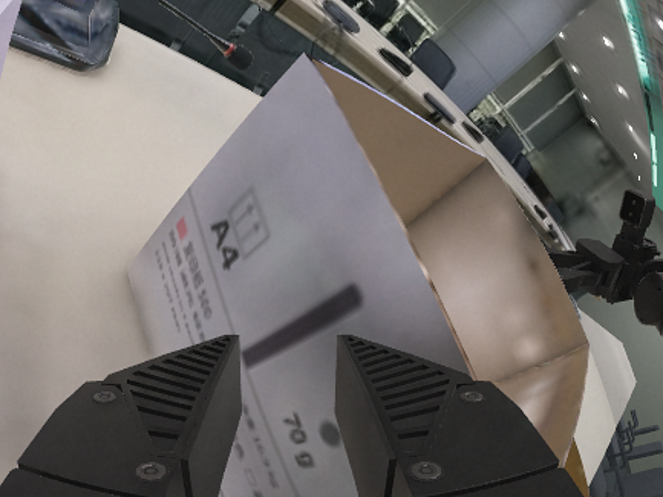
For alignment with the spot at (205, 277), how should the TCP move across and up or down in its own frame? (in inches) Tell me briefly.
Go 1.8 inches to the left and 0.6 inches up.
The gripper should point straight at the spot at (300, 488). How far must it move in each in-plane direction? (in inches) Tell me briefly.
Just 0.2 inches to the right and 3.3 inches down.
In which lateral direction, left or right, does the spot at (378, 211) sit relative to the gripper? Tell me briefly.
Easy: right.
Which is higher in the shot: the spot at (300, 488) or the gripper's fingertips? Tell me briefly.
The gripper's fingertips are higher in the shot.
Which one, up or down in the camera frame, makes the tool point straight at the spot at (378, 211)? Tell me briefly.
The answer is up.
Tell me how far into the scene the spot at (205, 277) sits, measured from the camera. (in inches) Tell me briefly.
Approximately 8.5 inches.
